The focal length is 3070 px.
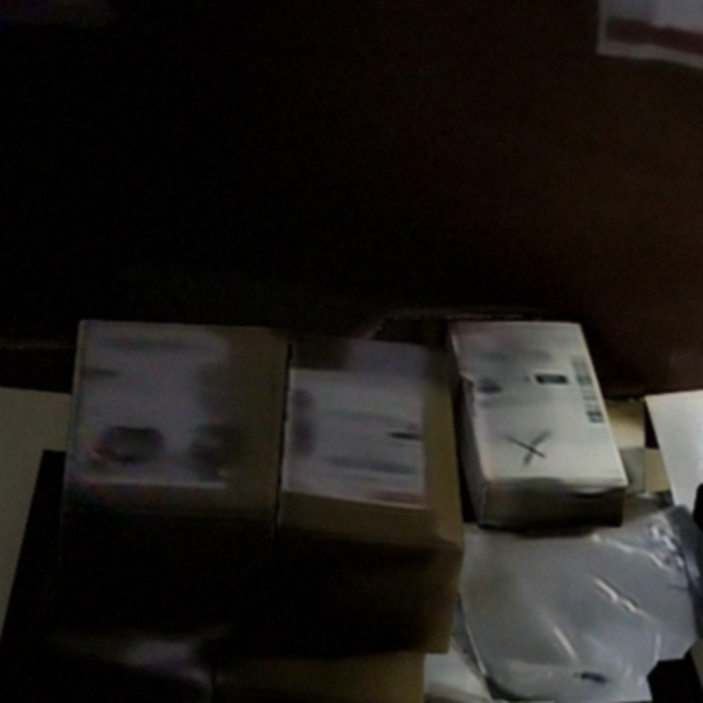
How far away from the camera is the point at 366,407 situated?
63.08 inches

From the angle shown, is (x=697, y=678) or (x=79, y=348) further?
(x=79, y=348)

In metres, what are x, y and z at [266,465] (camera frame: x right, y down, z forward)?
(-0.043, 0.057, 1.542)

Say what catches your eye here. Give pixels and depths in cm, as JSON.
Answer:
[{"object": "dark parcel", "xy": [85, 681], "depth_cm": 153.4}, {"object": "labelled cardboard parcel", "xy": [176, 394], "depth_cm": 158.0}, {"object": "small cardboard parcel", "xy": [562, 457], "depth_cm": 162.7}]

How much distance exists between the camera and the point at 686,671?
1.408 metres

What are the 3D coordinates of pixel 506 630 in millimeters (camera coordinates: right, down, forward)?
(81, 146, 1605)

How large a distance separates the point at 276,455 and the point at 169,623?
102 mm

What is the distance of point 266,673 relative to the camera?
1.552m

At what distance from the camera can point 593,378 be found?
1.675 metres

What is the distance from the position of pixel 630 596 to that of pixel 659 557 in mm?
29

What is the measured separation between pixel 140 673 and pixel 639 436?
0.337 m

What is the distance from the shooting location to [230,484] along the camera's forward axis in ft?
5.017

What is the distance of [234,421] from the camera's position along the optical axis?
1567 millimetres

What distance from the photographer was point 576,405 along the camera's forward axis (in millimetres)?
1657

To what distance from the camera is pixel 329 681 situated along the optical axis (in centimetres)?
155.2

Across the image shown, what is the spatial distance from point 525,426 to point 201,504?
0.211m

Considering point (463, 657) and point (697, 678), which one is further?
point (463, 657)

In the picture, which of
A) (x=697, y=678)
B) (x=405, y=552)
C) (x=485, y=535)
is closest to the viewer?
(x=697, y=678)
